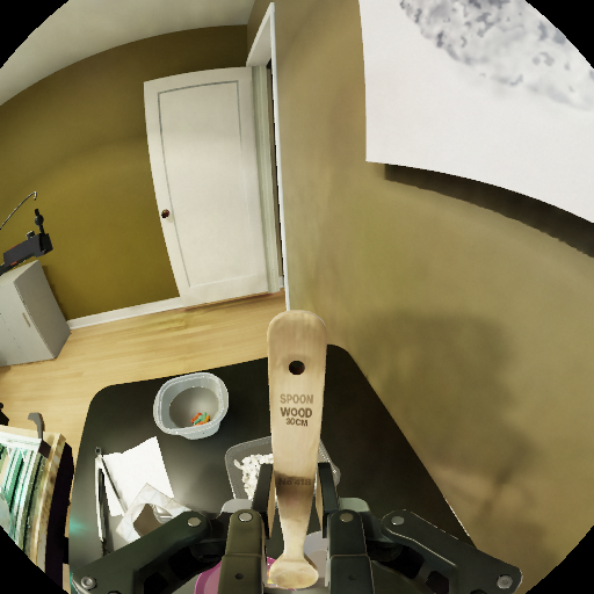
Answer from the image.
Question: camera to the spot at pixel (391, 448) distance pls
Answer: 46.5 cm.

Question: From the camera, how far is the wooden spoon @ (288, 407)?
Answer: 9.7 cm.

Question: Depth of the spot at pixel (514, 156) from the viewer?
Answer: 15.3 cm.

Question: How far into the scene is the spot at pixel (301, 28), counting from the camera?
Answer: 51.6 cm.

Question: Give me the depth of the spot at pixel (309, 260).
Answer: 97.5 cm.

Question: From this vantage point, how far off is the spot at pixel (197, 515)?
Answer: 6.7 cm.

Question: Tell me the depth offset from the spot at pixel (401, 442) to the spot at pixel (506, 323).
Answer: -23.4 cm.

